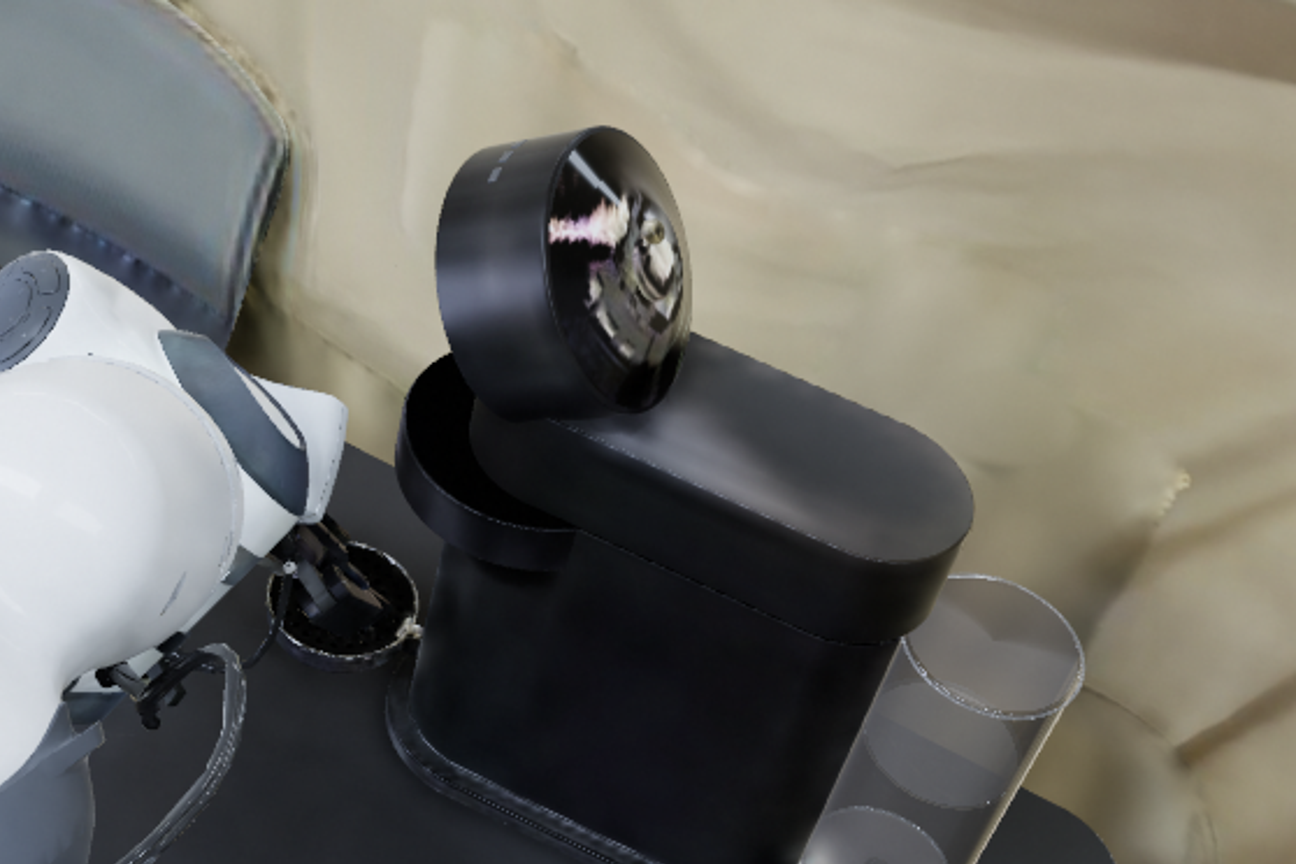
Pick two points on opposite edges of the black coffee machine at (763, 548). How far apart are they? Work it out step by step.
True size ≈ 26.4 cm
Edge pixels: (423, 522), (953, 564)
Size in pixels = √((953 − 423)² + (564 − 522)²) = 532 px
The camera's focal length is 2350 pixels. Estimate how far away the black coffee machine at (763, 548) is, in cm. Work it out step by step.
Depth = focal length × true size / size in pixels = 2350 × 26.4 / 532 = 116.6 cm
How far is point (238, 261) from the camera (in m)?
1.659
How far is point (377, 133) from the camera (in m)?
1.578
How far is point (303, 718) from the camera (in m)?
1.364
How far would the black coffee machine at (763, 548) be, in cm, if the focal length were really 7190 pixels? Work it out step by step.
Depth = focal length × true size / size in pixels = 7190 × 26.4 / 532 = 356.8 cm
